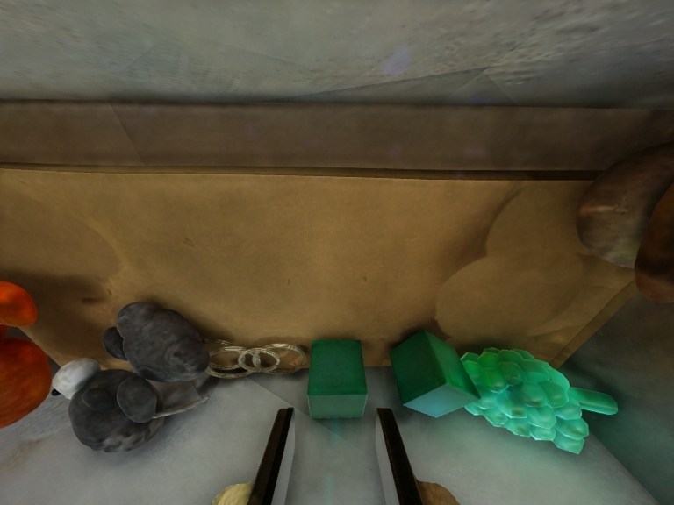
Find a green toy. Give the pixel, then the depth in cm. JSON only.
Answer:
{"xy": [513, 373], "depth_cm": 10.0}

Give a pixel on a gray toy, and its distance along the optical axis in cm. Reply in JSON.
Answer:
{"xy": [95, 408], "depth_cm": 8.5}

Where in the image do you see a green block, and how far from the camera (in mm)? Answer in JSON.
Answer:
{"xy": [343, 393], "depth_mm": 97}

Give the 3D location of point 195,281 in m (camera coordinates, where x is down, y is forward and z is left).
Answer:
(0.014, 0.097, 0.069)

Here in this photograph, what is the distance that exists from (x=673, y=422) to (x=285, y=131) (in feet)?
0.63

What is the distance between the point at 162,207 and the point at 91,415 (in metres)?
0.10

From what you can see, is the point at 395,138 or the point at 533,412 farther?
the point at 533,412

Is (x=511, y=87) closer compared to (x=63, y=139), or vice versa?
(x=511, y=87)

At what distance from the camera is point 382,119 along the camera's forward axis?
0.07 m

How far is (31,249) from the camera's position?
9.1cm

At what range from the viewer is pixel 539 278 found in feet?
0.32

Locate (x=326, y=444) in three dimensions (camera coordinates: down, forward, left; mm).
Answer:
(98, 102, 6)

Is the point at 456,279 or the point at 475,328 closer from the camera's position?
the point at 456,279

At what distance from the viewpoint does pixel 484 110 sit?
0.07 metres

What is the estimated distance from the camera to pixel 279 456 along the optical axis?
7.1 centimetres

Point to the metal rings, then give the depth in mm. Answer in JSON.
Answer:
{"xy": [263, 348], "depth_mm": 119}

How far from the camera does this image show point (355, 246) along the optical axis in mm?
85

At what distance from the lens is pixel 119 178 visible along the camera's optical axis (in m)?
0.07

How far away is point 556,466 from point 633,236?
0.12 meters

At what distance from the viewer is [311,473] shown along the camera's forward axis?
92mm

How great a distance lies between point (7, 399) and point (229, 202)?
0.12m
